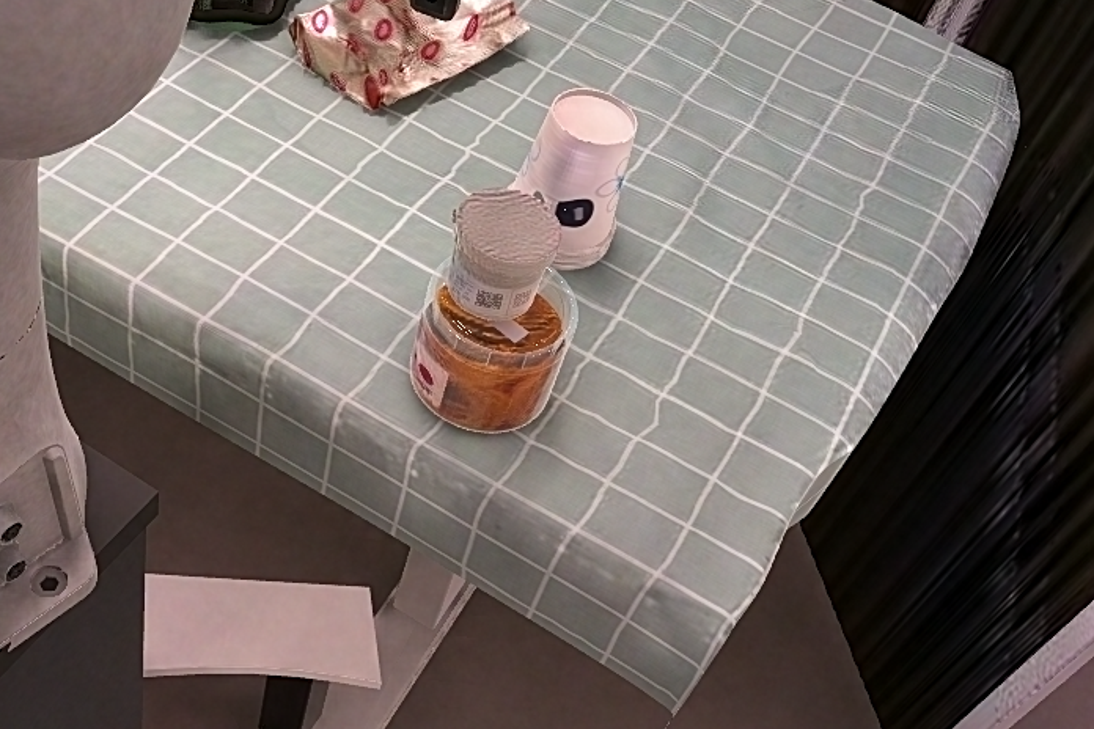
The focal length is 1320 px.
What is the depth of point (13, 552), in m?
0.577
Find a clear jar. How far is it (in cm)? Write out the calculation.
Position in the image: (469, 407)
Edge pixels: (410, 357), (546, 401)
Size in the image = sqrt((546 - 410)^2 + (401 - 357)^2) = 143 px
Physical size: about 7.9 cm
Distance = focal length * physical size / size in the image = 1320 * 7.9 / 143 = 72.9 cm
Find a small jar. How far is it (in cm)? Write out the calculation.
Position in the image: (513, 291)
Edge pixels: (448, 274), (532, 299)
Size in the image = sqrt((532 - 448)^2 + (299 - 274)^2) = 88 px
Physical size: about 4.6 cm
Distance = focal length * physical size / size in the image = 1320 * 4.6 / 88 = 69.0 cm
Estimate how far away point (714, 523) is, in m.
0.711
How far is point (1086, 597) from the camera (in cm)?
111.1
